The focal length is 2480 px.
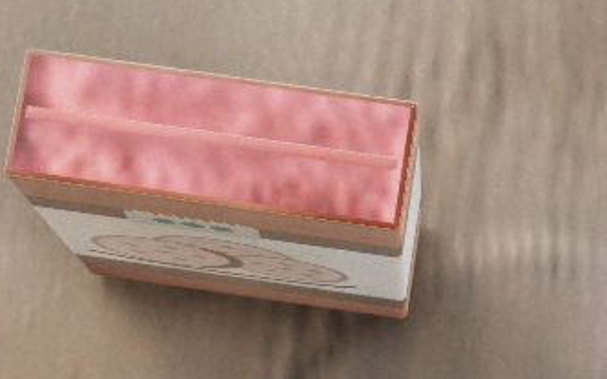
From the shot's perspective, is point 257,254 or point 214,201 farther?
point 257,254

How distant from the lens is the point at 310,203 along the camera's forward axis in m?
0.286

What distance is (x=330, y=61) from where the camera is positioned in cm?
36.8

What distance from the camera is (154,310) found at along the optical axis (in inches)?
14.25

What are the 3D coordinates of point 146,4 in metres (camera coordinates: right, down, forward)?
(-0.023, -0.028, 0.371)

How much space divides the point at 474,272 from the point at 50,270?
62 mm

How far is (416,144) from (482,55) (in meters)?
0.072

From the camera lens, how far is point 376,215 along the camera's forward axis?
285mm

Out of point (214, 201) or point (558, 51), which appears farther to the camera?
point (558, 51)

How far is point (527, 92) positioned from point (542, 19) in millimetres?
11

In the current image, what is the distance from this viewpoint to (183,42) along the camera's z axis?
0.369m

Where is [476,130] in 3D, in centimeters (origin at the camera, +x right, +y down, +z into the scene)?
(2.6, -0.9, 36.5)

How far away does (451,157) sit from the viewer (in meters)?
0.364

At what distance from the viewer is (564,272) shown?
36.0 centimetres

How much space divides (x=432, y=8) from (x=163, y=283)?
5.7 cm

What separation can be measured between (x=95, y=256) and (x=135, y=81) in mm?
57

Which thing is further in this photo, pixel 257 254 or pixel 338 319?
pixel 338 319

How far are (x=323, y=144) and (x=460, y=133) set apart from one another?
0.080m

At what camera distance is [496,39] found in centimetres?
36.7

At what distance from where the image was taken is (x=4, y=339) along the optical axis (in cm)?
36.2

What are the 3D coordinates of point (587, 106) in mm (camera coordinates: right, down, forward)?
(42, -12, 364)

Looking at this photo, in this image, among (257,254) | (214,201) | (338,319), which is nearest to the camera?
(214,201)

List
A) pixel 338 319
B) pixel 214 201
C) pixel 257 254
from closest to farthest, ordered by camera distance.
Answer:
pixel 214 201
pixel 257 254
pixel 338 319
